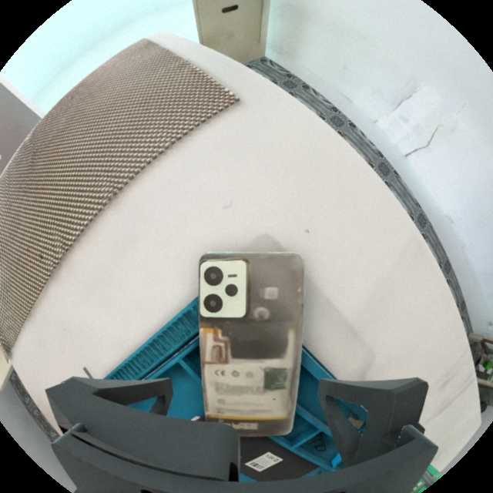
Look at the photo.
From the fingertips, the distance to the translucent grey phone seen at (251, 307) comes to 5.9 centimetres.
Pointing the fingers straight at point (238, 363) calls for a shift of 0.5 centimetres to the left and 1.3 centimetres up.
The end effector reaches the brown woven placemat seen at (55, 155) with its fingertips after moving 26.2 centimetres to the left, 22.8 centimetres up and 3.4 centimetres forward.
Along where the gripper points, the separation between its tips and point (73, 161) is 3.5 centimetres.
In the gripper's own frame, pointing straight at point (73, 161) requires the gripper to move up.
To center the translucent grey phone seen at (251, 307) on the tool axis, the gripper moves 0.4 centimetres to the right and 5.7 centimetres up.
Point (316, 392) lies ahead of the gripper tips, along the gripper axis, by 4.4 centimetres.
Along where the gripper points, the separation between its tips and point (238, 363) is 2.0 centimetres.
